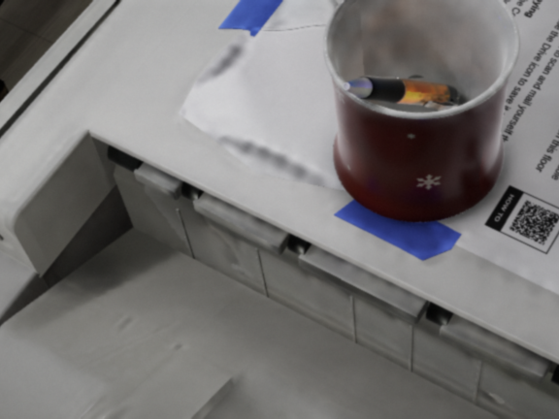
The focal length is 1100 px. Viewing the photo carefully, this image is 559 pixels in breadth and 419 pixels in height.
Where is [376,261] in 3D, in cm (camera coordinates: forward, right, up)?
(56.8, 5.0, -2.7)

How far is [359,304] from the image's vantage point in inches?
24.53

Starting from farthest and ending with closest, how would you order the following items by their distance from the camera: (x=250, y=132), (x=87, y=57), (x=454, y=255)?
(x=87, y=57) > (x=250, y=132) > (x=454, y=255)

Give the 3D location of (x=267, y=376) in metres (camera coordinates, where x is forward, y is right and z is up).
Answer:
(0.622, -0.007, -0.094)

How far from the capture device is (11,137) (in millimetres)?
633

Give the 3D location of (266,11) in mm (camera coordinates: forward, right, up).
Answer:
(666, -8, 120)

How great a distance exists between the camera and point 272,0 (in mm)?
670

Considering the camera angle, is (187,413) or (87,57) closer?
(187,413)

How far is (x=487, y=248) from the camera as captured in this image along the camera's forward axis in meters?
0.566

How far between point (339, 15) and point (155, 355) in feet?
0.723

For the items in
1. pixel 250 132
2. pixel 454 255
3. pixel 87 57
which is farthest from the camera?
pixel 87 57

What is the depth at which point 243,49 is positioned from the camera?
651mm

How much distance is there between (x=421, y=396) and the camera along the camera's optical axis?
62.7 centimetres

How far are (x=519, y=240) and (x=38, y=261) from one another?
0.276 meters

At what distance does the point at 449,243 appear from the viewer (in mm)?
569

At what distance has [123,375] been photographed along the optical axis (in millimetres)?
606

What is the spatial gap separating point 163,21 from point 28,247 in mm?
160

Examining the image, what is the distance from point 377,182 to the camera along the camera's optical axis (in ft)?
1.843

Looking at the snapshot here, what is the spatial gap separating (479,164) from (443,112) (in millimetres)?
67

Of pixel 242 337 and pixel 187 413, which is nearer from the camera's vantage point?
pixel 187 413

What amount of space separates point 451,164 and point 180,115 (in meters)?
0.171

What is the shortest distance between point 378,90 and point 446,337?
15.1cm

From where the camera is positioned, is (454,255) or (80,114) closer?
(454,255)
